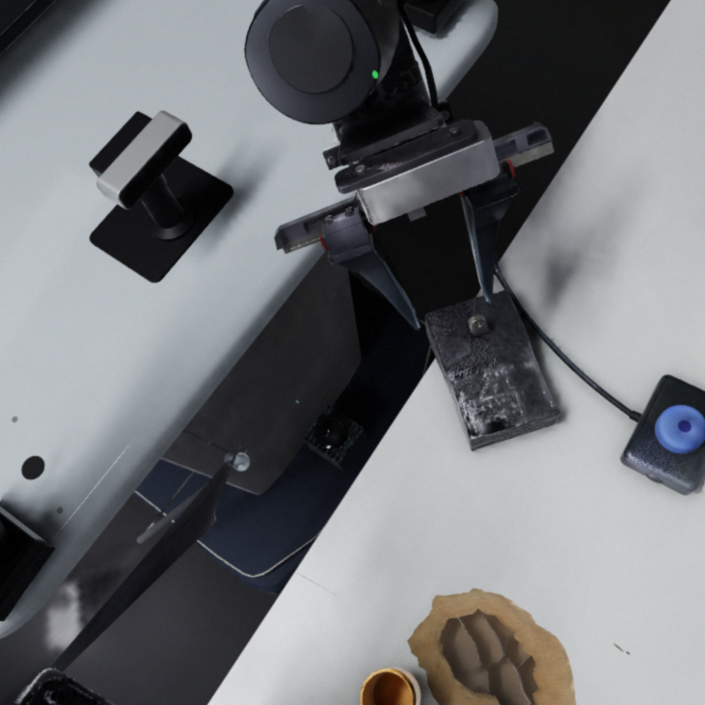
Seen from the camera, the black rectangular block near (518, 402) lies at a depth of 51.5 cm.
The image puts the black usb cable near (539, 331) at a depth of 55.9 cm.
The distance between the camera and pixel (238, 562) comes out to 113.7 cm.
